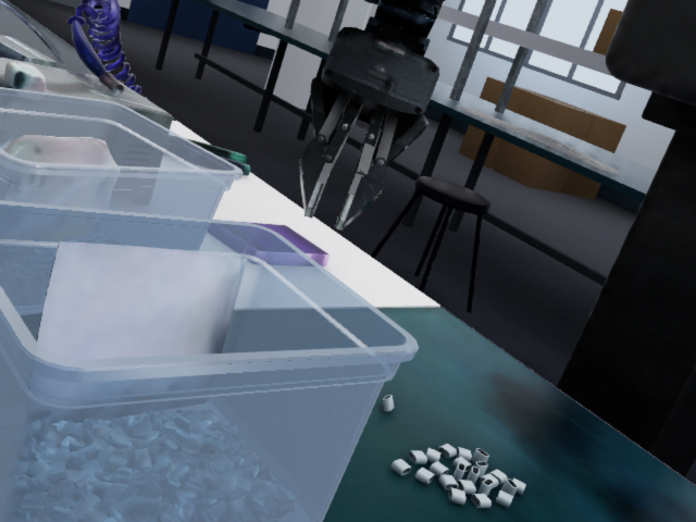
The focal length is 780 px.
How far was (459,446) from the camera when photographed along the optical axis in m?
0.584

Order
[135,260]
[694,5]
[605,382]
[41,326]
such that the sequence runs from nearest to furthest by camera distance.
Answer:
[41,326] → [135,260] → [694,5] → [605,382]

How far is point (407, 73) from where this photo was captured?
0.567m

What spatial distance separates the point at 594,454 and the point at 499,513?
169 millimetres

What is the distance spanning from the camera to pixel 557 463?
0.610 metres

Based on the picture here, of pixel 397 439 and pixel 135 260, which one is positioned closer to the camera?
pixel 135 260

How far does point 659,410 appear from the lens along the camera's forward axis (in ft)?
3.126

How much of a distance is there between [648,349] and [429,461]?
1.716ft

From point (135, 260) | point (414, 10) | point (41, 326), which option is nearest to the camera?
point (41, 326)

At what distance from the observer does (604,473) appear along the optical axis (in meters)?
0.621

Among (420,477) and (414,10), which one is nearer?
(420,477)

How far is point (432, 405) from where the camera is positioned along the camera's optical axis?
2.081 ft

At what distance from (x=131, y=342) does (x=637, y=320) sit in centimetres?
71.5

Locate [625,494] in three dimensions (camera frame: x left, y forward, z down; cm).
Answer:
(-21.3, 60.1, 17.9)

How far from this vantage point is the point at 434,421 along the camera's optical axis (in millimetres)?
609

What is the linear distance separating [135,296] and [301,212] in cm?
59.9

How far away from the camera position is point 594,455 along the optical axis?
647 millimetres

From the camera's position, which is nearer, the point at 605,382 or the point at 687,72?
the point at 687,72

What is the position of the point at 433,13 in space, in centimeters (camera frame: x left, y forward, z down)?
(-6.1, 55.6, -17.6)

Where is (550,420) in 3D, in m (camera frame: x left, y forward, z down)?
(-0.177, 0.684, 0.139)

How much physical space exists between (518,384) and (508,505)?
22.5 centimetres

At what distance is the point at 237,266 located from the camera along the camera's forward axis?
0.497m

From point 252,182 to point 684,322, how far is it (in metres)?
0.592
